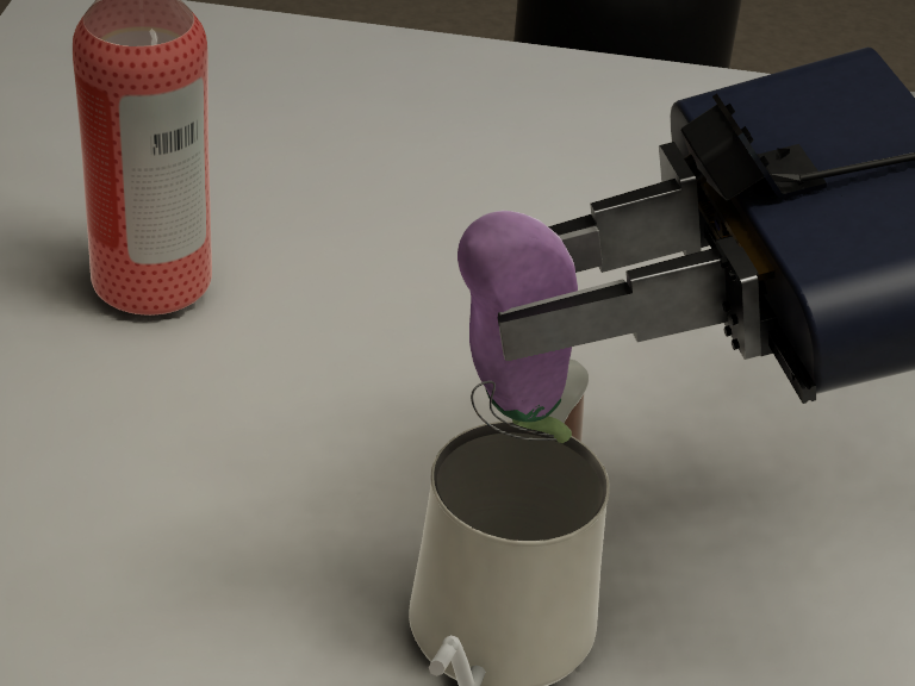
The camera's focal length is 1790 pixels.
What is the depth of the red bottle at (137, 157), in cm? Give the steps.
Real size ≈ 6.1 cm
Opposite edges: (82, 158), (208, 156)
Size in the image = √((208 - 82)² + (158 - 156)²) = 126 px
Depth = focal length · real size / size in the image = 1790 · 6.1 / 126 = 86.7 cm
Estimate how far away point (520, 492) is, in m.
0.775
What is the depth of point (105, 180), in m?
0.872
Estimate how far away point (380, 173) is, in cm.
104.4
